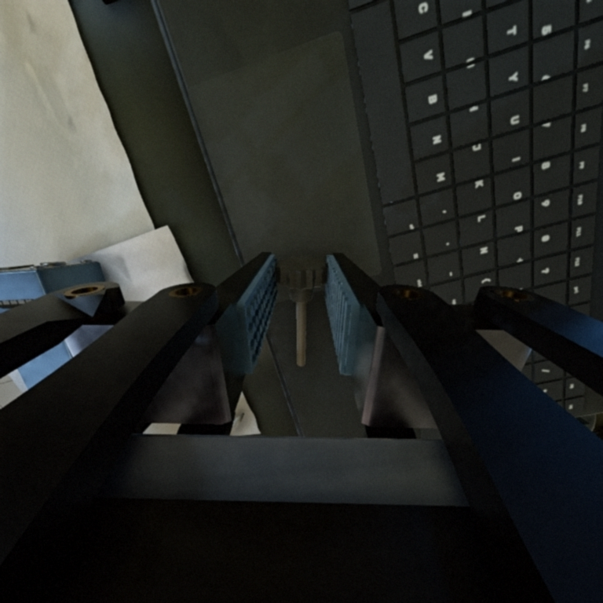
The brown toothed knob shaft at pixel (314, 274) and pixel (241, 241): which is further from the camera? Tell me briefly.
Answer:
The more distant is pixel (241, 241).
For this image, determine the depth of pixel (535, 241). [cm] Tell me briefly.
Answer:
Maybe 13.2cm.
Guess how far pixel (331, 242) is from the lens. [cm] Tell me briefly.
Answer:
I'd estimate 13.6cm.
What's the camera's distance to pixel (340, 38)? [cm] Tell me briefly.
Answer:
About 11.0cm from the camera.
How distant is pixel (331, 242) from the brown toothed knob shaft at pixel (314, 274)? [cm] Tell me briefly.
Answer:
approx 5.1cm
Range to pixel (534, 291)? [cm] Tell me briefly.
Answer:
Roughly 14.0cm from the viewpoint.
